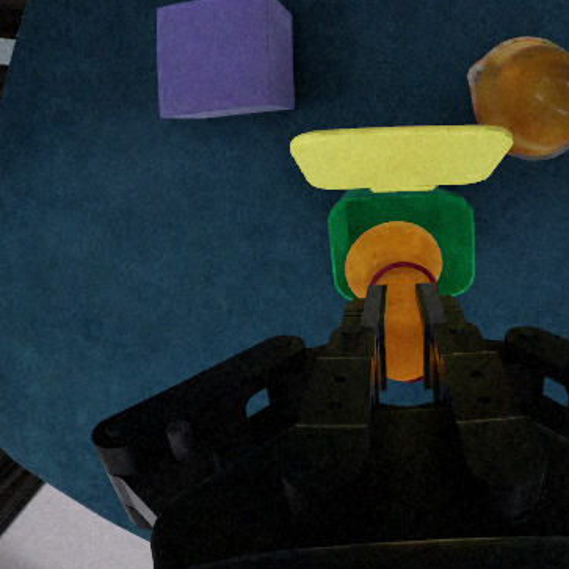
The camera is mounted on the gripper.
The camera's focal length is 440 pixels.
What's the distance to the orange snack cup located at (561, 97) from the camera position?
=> 20 centimetres
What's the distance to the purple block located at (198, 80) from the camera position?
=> 24 centimetres
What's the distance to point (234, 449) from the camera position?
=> 10 centimetres
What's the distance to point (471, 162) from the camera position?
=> 17 centimetres
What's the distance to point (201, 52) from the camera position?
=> 23 centimetres
